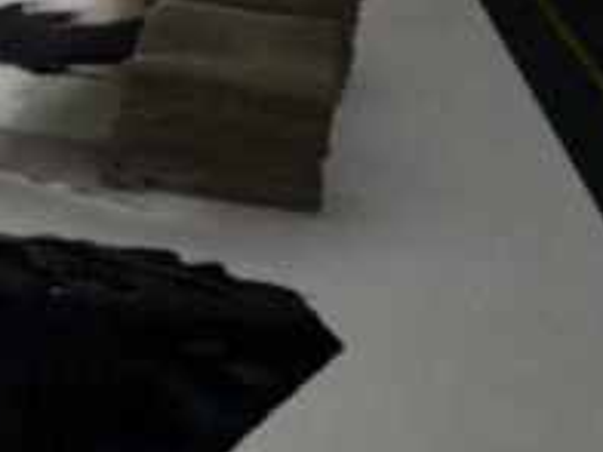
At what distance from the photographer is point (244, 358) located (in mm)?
1559

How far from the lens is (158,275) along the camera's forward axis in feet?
5.462

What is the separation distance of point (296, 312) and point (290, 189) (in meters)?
0.339

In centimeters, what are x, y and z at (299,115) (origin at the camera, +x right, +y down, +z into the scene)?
(-0.3, -16.6, 189.5)

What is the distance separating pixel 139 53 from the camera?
1.959 meters

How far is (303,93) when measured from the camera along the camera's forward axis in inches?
74.04

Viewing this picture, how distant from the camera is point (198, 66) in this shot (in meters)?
1.888

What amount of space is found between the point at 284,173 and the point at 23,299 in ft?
1.952

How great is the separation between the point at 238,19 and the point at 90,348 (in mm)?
899

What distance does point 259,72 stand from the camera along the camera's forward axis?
190.6 centimetres

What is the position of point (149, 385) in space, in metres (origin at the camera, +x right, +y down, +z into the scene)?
(-0.178, 0.186, 1.470)

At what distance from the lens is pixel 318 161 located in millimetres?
1941

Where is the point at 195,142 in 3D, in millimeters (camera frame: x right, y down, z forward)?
(-162, -127, 1918)

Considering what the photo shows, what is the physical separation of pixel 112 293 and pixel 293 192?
484 millimetres

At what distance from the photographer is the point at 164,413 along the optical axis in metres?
1.425

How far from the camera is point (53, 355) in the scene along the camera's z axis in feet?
4.516
